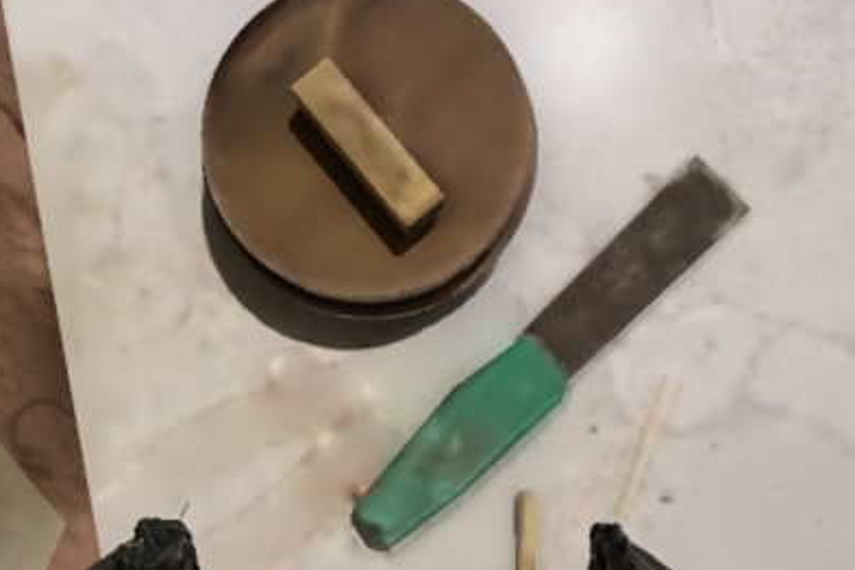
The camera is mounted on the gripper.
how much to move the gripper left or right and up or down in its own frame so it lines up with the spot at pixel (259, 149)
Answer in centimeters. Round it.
Left 4cm, up 3cm
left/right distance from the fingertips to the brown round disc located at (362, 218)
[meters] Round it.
Left 0.01m
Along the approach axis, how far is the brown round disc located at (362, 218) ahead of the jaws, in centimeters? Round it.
14cm
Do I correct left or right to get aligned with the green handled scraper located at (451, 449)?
Right
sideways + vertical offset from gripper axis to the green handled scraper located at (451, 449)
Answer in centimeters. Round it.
Right 2cm, down 7cm
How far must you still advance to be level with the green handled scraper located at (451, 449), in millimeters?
119mm
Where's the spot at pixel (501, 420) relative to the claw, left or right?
Right
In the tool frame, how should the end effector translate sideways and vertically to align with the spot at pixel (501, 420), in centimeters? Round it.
Right 4cm, down 6cm
